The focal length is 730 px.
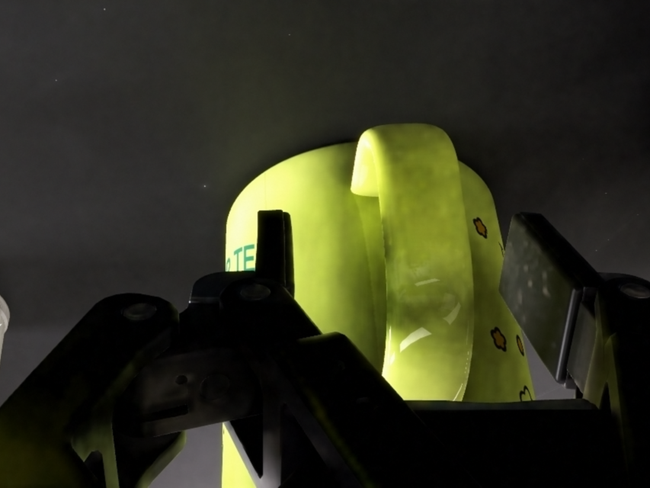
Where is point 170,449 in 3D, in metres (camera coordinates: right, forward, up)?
(-0.025, 0.120, -0.034)

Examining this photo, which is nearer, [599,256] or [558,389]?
[599,256]

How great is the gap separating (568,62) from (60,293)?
184 mm

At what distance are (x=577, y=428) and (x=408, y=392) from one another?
0.05 meters

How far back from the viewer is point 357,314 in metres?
0.17

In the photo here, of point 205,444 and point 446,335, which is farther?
point 205,444

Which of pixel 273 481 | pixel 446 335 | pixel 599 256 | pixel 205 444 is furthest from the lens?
pixel 205 444

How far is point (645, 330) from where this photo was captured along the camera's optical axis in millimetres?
115

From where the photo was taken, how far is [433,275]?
0.457 feet

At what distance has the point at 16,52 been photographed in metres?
0.17

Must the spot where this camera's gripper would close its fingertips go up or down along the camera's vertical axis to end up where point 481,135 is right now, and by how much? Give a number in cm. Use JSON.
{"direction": "up", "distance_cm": 3.0}

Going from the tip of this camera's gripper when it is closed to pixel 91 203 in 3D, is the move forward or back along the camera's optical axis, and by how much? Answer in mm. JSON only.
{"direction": "forward", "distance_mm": 46}

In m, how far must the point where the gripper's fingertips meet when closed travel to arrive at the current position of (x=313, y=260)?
0.02

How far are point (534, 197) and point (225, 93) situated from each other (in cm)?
10.2

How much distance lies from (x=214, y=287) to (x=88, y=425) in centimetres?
4.5

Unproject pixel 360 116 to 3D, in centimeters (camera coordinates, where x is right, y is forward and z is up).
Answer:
(0.9, 19.4, 3.4)

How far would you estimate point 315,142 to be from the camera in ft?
0.66

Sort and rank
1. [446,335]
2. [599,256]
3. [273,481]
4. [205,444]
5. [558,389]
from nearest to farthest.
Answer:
[273,481] < [446,335] < [599,256] < [558,389] < [205,444]

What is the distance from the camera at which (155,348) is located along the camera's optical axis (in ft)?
0.36

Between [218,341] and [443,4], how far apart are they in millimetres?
96

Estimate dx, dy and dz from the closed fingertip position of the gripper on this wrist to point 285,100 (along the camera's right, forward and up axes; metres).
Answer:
(-0.027, 0.015, 0.037)

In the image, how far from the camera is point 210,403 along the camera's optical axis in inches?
4.72

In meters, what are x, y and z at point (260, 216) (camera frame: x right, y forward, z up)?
(-0.014, 0.159, 0.006)

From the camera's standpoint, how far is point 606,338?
11.4 centimetres

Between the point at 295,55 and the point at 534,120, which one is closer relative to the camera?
the point at 295,55

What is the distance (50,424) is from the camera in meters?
0.09

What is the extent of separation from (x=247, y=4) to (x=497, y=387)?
0.10 metres
